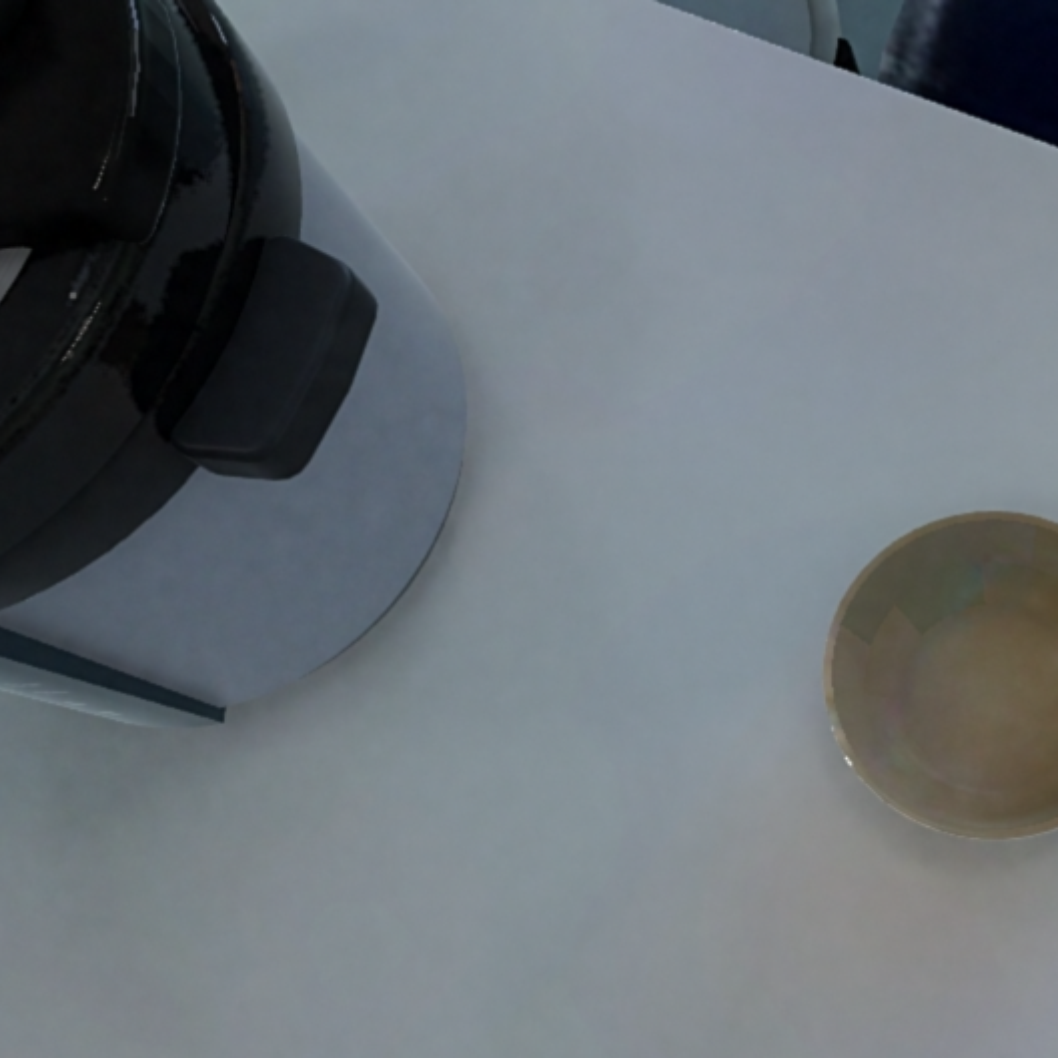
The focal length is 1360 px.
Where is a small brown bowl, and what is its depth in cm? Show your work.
Location: (1034, 704)
Opposite edges: (993, 511), (993, 839)
Size in the image = 839 - 511 = 328 px
Physical size ≈ 11.8 cm
Distance = focal length × physical size / size in the image = 1360 × 11.8 / 328 = 48.9 cm
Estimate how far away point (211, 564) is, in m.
0.471
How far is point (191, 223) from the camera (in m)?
0.391
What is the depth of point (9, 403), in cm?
35.9
